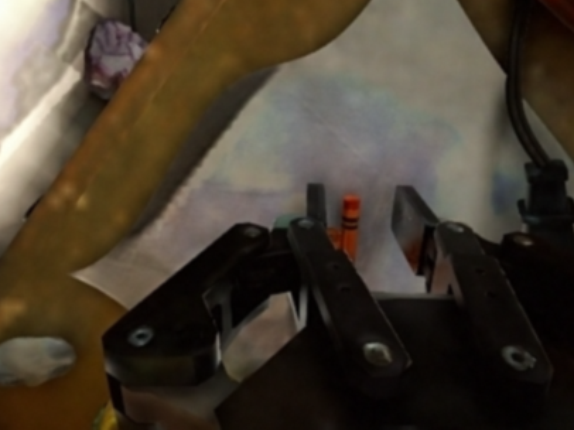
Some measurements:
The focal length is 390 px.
[INFO] measured fingertip distance to pixel column 512, row 92: 8 cm
[INFO] measured fingertip distance to pixel column 308, row 101: 5 cm
[INFO] measured fingertip distance to pixel column 286, row 84: 6 cm
